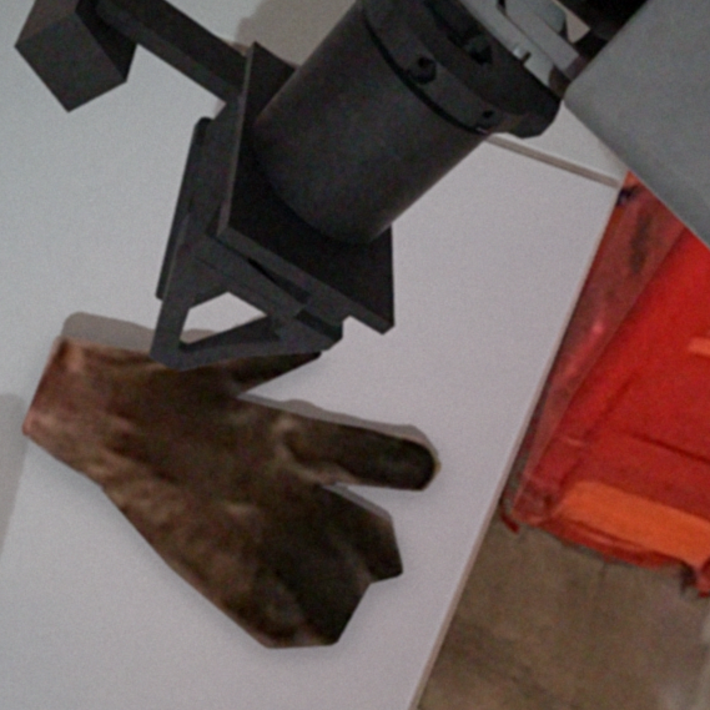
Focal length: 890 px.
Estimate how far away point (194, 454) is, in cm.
40.5
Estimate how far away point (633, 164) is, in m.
0.194
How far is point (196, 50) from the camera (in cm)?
26.5
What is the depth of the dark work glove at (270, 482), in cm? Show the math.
True size ≈ 16.6 cm
Endpoints: (111, 345), (385, 580)
Size in pixels = √((385 − 111)² + (580 − 345)²) = 361 px
Distance = focal length × true size ÷ size in pixels = 890 × 16.6 ÷ 361 = 40.9 cm
